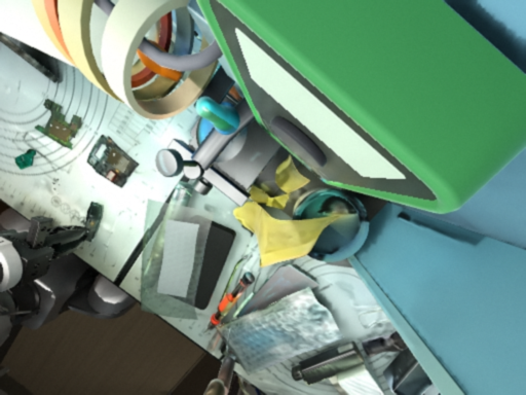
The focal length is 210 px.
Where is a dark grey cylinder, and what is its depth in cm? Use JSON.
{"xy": [321, 369], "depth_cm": 30.7}
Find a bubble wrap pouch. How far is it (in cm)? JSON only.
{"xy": [295, 332], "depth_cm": 29.2}
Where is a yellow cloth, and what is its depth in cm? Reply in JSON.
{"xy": [276, 234], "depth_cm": 22.9}
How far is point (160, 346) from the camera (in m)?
1.256
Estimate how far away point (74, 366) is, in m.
1.344
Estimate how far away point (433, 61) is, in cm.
3.9
